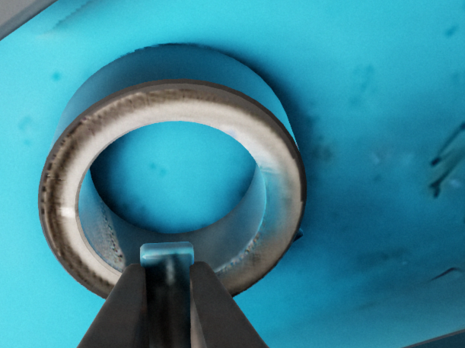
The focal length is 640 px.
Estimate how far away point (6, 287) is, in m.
0.156
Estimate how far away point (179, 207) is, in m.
0.145
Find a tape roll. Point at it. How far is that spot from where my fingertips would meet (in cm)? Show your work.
Where the fingertips would meet: pixel (167, 288), depth ≈ 11.6 cm
Tape roll: pixel (85, 125), depth ≈ 11.2 cm
Forward = object depth - fingertip depth = 11.2 - 11.6 = -0.4 cm
Right of the fingertips ≈ -1.4 cm
Down from the fingertips ≈ -2.9 cm
Total distance = √(forward² + right² + down²) = √((-0.4)² + (-1.4)² + (-2.9)²) = 3.2 cm
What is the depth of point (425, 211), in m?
0.146
